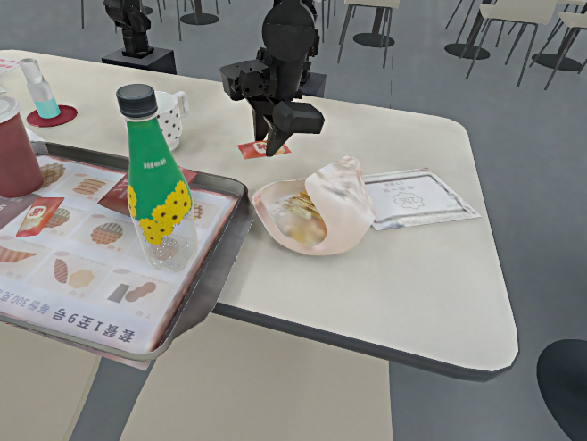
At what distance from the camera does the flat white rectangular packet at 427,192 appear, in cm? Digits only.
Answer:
56.7
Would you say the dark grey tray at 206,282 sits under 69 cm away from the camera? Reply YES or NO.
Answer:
YES.
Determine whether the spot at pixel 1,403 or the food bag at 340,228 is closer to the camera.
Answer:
food bag at 340,228
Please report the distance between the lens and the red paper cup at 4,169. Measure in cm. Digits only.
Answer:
43.9
